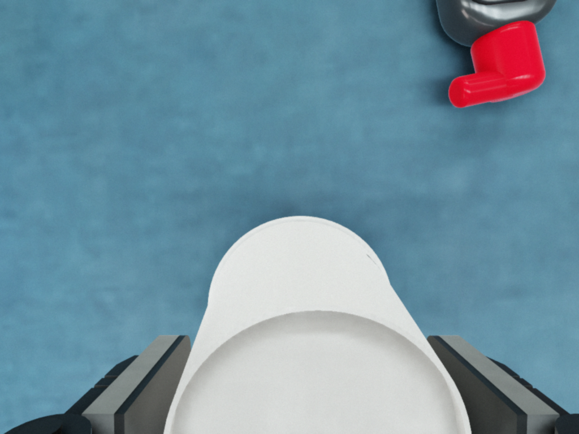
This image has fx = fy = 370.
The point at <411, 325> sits 71 millimetres from the camera.
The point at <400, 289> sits 195 millimetres from the camera.
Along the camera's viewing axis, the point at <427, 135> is 191 millimetres out.
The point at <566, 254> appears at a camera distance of 192 millimetres.
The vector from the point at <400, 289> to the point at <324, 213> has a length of 56 millimetres.
